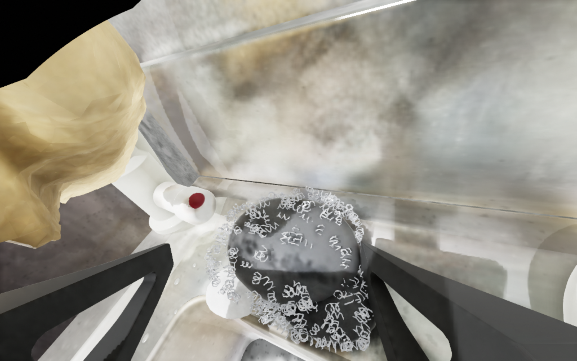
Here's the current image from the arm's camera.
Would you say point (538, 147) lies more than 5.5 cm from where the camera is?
Yes
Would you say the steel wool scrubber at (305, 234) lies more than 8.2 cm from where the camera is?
Yes
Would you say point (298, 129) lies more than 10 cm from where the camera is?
Yes
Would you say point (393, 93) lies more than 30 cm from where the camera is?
No
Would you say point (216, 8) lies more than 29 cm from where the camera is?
No
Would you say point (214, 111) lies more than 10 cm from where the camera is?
Yes
